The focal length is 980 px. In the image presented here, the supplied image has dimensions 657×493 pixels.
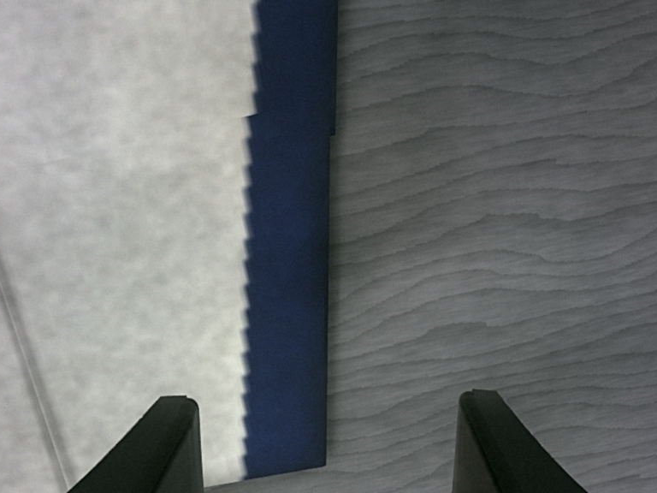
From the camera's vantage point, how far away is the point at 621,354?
0.694ft

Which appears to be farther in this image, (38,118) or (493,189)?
(493,189)

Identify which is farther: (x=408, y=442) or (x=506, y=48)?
(x=408, y=442)

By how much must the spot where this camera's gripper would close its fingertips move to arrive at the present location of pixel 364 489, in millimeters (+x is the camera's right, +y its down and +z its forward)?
(8, 19, 60)

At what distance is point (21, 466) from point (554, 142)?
4.67 inches

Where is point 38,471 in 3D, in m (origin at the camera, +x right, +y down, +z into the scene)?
(-0.055, 0.043, 0.187)

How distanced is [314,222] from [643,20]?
0.239ft

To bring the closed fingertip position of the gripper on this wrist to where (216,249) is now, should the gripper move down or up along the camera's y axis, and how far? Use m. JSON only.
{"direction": "up", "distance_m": 0.032}

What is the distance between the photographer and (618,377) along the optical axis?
0.701ft

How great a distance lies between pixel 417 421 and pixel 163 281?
0.064 meters

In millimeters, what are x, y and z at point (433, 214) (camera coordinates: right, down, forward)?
(20, -6, 190)

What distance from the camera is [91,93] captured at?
0.537ft

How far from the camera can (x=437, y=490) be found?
0.215 meters

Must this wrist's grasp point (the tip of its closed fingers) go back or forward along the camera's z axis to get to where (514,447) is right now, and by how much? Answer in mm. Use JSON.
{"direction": "back", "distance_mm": 26}

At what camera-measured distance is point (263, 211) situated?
0.177 meters

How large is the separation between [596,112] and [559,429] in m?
0.071

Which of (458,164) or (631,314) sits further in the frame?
(631,314)

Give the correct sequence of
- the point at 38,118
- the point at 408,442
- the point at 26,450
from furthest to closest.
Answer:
the point at 408,442
the point at 26,450
the point at 38,118

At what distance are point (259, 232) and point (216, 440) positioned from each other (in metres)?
0.044

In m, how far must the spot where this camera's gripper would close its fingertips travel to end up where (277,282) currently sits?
0.043

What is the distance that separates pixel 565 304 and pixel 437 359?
29 mm

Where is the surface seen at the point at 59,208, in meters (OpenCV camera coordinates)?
(-0.046, -0.007, 0.170)

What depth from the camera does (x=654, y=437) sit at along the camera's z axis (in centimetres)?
22.2

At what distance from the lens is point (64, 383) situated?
182 mm

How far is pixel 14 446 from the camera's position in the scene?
184mm

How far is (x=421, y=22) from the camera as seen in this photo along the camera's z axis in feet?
0.576

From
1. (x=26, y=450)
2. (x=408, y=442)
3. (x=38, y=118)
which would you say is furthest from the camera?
(x=408, y=442)
